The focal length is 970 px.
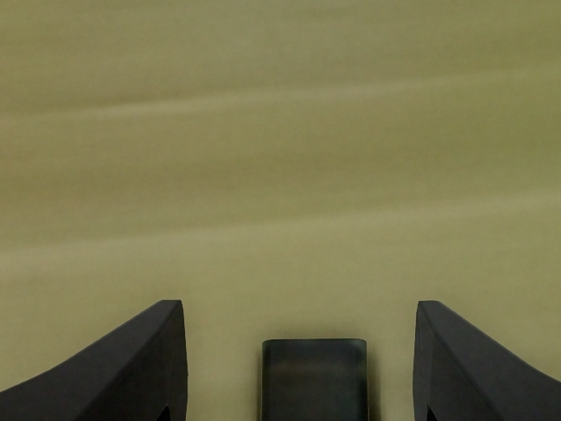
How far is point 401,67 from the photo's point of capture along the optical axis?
182mm

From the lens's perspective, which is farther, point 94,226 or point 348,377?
point 94,226

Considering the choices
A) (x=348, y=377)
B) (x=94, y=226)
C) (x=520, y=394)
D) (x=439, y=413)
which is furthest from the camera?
(x=94, y=226)

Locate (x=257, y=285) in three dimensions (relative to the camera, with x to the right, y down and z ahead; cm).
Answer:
(-0.4, 1.3, 16.6)

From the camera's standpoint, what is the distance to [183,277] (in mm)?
167

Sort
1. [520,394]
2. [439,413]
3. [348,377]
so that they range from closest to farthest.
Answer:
[520,394] → [439,413] → [348,377]

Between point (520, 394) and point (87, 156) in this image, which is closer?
point (520, 394)

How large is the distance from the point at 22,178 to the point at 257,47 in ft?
0.163

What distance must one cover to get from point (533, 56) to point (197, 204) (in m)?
0.069

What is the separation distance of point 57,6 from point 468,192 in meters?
0.087

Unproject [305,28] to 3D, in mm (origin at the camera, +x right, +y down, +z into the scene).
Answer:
(5, -35, 186)

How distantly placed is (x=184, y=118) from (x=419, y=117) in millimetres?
43

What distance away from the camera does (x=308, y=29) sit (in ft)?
0.609

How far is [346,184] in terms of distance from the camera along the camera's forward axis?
173mm

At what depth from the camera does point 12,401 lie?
82mm

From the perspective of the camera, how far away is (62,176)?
0.577 feet

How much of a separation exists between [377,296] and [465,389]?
0.246 feet

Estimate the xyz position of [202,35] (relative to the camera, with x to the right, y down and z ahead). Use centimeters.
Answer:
(-1.5, -3.3, 18.6)

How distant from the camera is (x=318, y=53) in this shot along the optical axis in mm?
184

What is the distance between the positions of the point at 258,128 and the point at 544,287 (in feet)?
0.190

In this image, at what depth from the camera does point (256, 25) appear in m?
0.187

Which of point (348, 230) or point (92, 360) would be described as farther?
point (348, 230)

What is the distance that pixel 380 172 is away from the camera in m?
0.173
